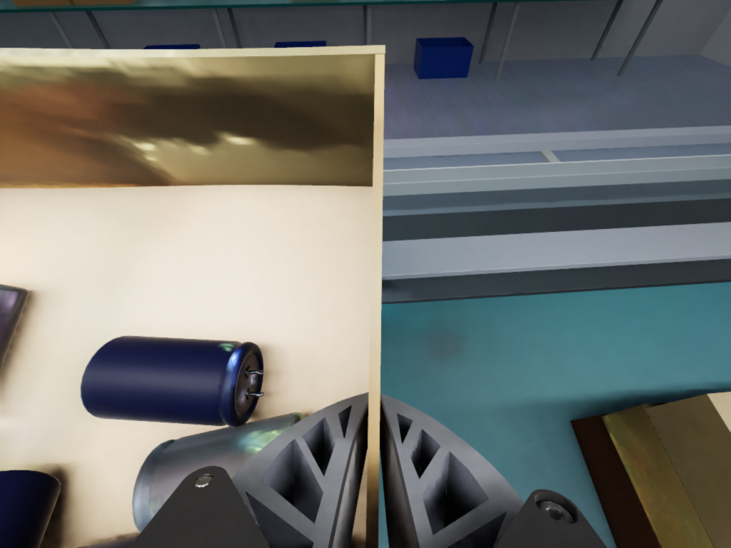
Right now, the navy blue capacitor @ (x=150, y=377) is 3.5 inches from the gripper tips.
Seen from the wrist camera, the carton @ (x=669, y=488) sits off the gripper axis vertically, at 8.4 inches down.
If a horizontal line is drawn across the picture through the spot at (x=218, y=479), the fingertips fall above it.
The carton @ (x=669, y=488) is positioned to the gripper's right.
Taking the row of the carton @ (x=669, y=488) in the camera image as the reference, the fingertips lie above it.
